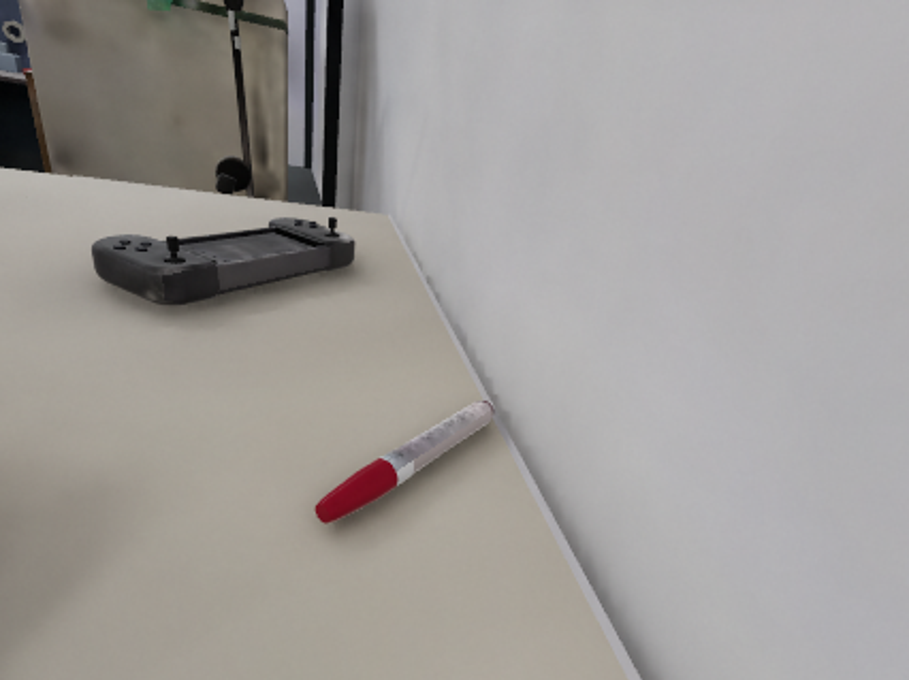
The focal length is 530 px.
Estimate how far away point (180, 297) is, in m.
0.395
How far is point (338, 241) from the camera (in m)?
0.525
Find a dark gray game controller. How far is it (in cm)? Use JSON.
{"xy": [306, 239], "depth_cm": 51.9}
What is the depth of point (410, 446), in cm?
27.5
